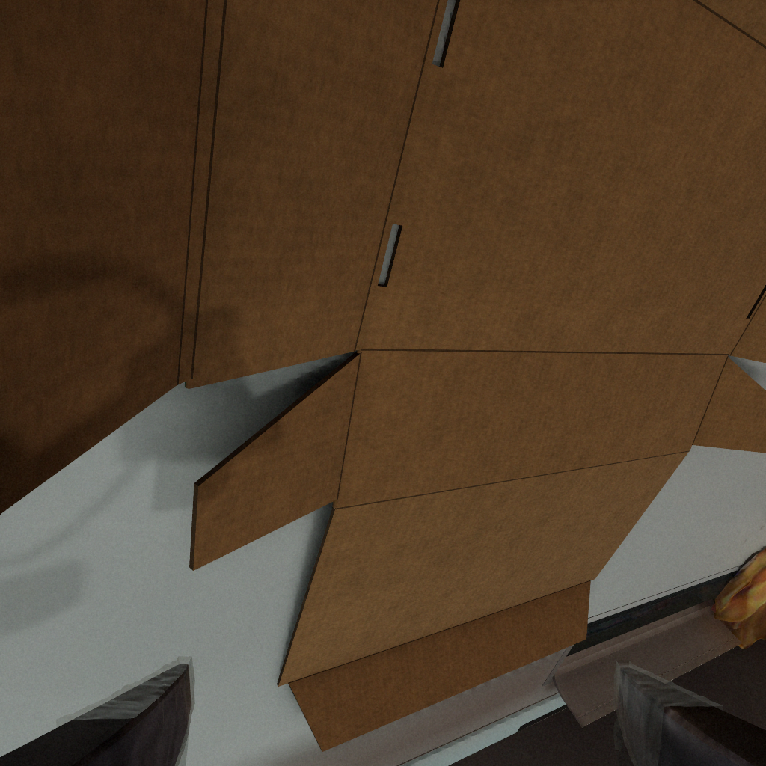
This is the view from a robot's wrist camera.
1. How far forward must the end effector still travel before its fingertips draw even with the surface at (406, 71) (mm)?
95 mm
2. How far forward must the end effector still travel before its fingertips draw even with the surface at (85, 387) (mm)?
23 mm
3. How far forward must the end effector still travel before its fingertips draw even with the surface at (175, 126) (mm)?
35 mm
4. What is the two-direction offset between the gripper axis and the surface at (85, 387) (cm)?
6.8 cm left, 5.4 cm up
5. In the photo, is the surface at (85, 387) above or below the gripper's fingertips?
above
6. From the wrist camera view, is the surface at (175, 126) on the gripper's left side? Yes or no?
yes
